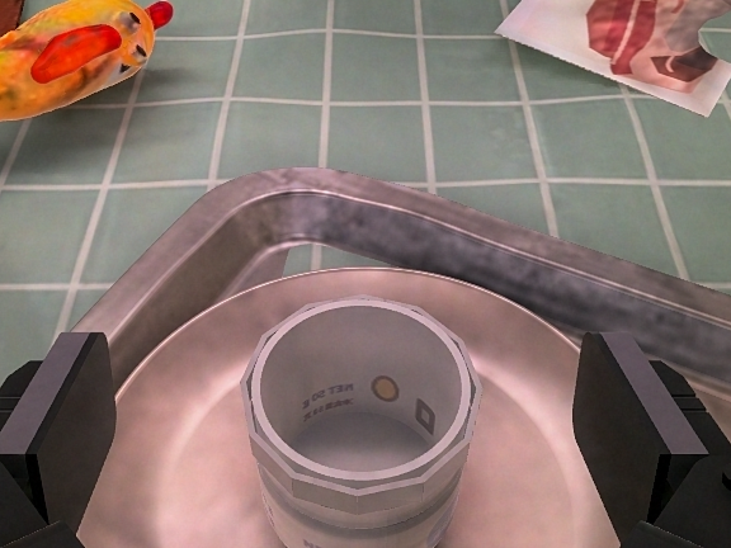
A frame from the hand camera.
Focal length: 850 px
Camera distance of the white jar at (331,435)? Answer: 21.8 centimeters
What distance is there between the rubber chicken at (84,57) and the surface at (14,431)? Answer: 19.8 centimeters
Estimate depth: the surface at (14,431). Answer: 11.6 centimeters
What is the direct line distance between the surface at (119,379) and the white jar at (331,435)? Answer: 6.0 centimeters
